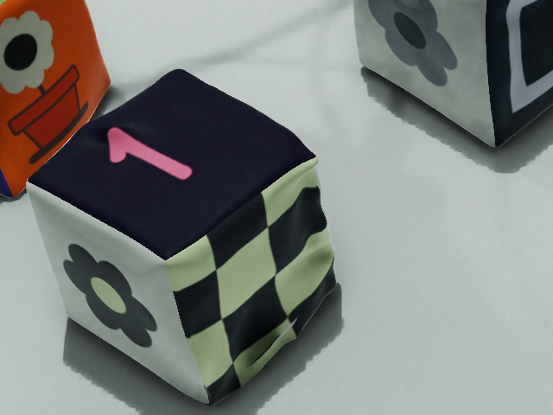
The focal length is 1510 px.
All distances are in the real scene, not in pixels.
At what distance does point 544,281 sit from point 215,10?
9.06 inches

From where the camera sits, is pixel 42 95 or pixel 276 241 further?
pixel 42 95

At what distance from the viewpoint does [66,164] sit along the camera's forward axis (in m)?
0.537

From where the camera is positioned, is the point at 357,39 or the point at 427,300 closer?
the point at 427,300

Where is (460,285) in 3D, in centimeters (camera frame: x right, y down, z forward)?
(7.0, 3.0, 57.0)

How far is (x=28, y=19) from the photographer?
2.041 ft

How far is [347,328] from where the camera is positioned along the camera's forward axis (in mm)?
565

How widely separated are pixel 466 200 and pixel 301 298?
86mm

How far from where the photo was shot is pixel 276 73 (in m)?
0.673

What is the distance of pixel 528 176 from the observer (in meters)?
0.603

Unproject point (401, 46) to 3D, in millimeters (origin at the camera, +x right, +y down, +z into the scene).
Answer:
(52, -67, 625)

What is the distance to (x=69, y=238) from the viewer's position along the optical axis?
53.2 cm

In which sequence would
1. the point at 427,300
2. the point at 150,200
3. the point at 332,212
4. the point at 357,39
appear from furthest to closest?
the point at 357,39 > the point at 332,212 > the point at 427,300 > the point at 150,200

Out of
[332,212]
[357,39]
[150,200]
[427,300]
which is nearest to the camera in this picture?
[150,200]

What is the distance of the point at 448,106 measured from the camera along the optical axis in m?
0.623

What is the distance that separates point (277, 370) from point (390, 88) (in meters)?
0.156

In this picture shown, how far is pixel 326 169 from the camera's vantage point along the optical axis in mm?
626

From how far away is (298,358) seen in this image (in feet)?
1.833

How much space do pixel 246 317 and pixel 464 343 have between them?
0.080 metres

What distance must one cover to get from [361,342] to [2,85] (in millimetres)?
188

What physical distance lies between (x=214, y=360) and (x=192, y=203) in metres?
0.060

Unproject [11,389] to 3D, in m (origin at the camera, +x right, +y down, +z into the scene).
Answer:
(-0.100, 0.069, 0.571)
